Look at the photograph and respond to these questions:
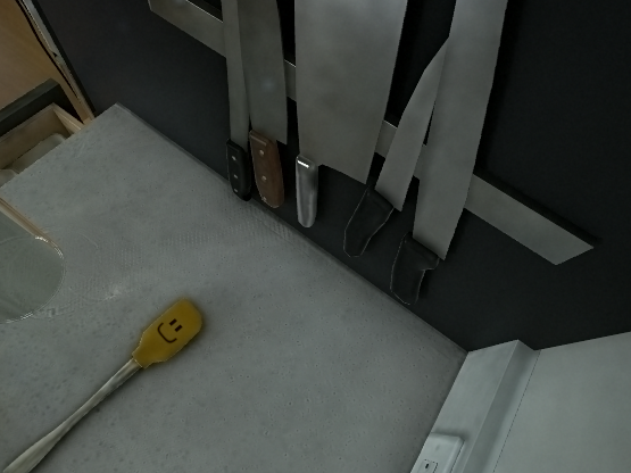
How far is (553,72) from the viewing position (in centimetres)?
19.5

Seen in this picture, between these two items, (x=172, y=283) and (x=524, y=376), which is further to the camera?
(x=172, y=283)

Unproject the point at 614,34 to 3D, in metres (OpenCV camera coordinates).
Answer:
(0.132, -0.090, 0.170)

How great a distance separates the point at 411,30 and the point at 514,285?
235 millimetres

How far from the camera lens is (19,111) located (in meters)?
0.602

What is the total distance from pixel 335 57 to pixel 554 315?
0.285 m

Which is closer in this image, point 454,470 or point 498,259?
point 498,259

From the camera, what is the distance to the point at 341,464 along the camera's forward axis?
0.417m

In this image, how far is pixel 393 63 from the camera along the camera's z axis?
0.227 meters

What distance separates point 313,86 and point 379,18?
0.260 ft

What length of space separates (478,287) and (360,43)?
256mm

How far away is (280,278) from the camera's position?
0.494m

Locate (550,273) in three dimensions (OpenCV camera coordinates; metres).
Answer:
(0.184, 0.029, 0.301)

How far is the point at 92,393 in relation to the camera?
407mm

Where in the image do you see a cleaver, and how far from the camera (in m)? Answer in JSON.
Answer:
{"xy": [333, 97], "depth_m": 0.276}

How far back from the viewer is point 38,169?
0.506m

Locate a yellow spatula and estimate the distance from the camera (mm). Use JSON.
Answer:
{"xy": [180, 326], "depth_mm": 434}

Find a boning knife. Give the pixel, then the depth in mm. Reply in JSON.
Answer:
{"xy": [404, 142], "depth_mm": 271}

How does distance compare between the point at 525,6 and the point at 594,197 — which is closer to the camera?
the point at 525,6

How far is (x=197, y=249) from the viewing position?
0.493 meters
